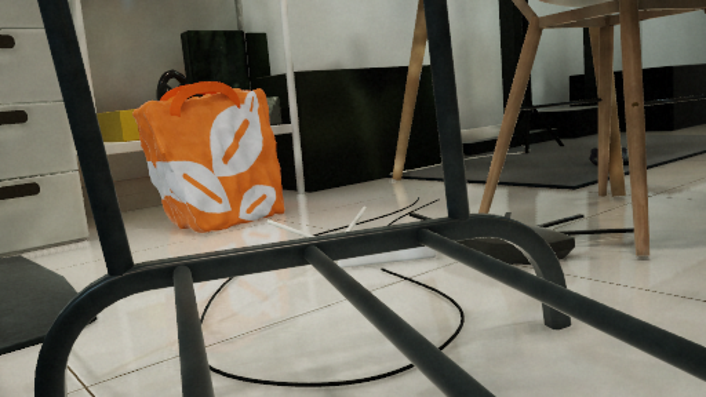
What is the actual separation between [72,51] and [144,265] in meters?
0.191

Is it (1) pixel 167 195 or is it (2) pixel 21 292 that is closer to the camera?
(2) pixel 21 292

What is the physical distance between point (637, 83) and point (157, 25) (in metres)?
1.428

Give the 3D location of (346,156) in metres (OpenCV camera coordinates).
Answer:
(-0.020, -0.135, 1.943)

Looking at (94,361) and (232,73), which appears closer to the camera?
(94,361)

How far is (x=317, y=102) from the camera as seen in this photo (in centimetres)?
185.9

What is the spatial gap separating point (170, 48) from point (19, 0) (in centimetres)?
61.6

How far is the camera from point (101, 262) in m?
1.183

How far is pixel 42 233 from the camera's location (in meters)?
1.336

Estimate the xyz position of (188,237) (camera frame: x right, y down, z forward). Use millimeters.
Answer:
(-367, 88, 1348)

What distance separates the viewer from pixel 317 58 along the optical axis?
2218 millimetres

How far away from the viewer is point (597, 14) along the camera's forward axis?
3.298ft

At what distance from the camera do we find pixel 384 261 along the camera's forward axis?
0.994 m

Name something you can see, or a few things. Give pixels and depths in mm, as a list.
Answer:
- clothes rack (437, 239): 563 mm
- orange shopping bag (213, 139): 1462 mm

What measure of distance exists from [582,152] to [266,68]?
1175 millimetres

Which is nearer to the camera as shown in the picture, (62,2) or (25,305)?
(62,2)

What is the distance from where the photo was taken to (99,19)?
5.720 feet

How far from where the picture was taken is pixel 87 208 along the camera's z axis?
1750mm
